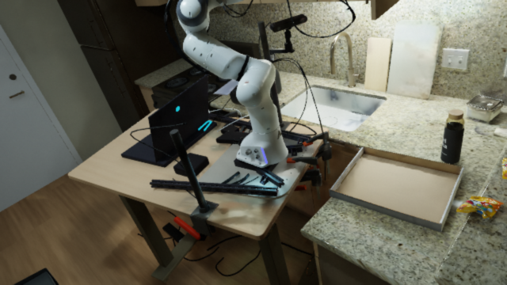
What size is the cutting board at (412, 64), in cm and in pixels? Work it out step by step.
Real span ≈ 41.4 cm
Edge pixels: (407, 97), (420, 19)
Span in pixels = √((420 - 407)² + (97 - 19)²) = 79 px
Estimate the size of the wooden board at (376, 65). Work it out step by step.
Real span ≈ 30.8 cm
Edge pixels: (375, 90), (379, 38)
Span in pixels = √((379 - 375)² + (90 - 38)²) = 52 px
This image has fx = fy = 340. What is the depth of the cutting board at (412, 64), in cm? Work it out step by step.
Distance from the camera = focal length × real span / span in pixels = 340 × 41.4 / 79 = 178.2 cm
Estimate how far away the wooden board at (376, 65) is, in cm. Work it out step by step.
Distance from the camera = focal length × real span / span in pixels = 340 × 30.8 / 52 = 201.4 cm
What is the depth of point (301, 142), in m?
1.52
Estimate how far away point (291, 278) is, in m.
2.07
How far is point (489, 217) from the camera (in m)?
1.00
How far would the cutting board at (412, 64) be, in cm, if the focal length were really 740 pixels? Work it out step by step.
Distance from the camera = focal length × real span / span in pixels = 740 × 41.4 / 79 = 387.8 cm
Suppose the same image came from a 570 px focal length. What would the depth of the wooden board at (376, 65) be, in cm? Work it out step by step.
Distance from the camera = focal length × real span / span in pixels = 570 × 30.8 / 52 = 337.6 cm
